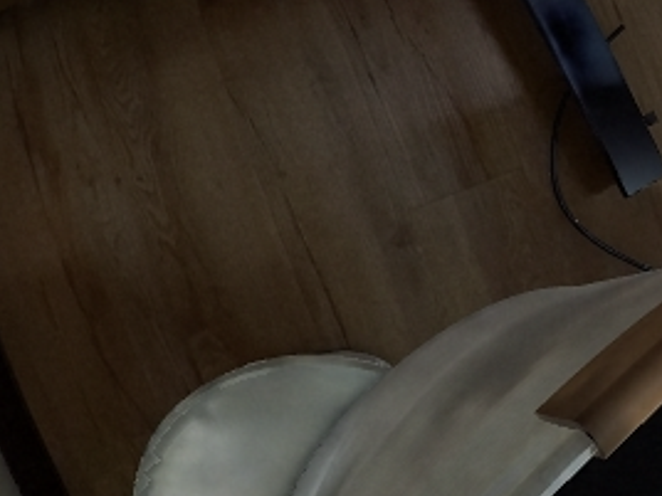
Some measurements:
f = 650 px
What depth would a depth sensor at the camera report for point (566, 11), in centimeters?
Looks like 79.0 centimeters.
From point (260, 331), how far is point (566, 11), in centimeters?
I get 61.0 centimeters.
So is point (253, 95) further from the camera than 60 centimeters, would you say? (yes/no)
yes
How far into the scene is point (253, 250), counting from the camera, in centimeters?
I'd estimate 88.5 centimeters.
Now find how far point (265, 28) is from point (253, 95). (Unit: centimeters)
The distance is about 9.8 centimeters.
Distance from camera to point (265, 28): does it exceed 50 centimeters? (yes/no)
yes
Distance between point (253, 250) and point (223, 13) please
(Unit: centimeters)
Close to 34.0 centimeters.
